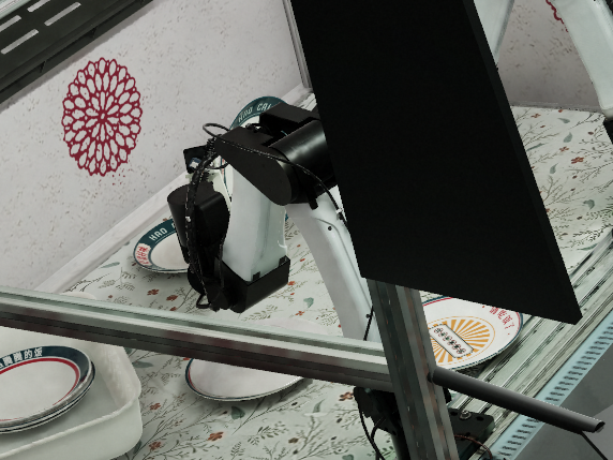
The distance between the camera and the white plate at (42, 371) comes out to 2.65 m.
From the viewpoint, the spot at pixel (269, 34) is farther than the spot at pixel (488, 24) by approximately 0.66 m.
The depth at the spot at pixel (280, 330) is 1.86 m.
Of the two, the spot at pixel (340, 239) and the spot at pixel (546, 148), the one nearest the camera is the spot at pixel (340, 239).
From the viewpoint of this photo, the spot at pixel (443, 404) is 1.76 m away.
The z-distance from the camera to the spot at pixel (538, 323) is 2.52 m.
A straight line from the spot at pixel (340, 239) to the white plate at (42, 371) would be 0.62 m long.
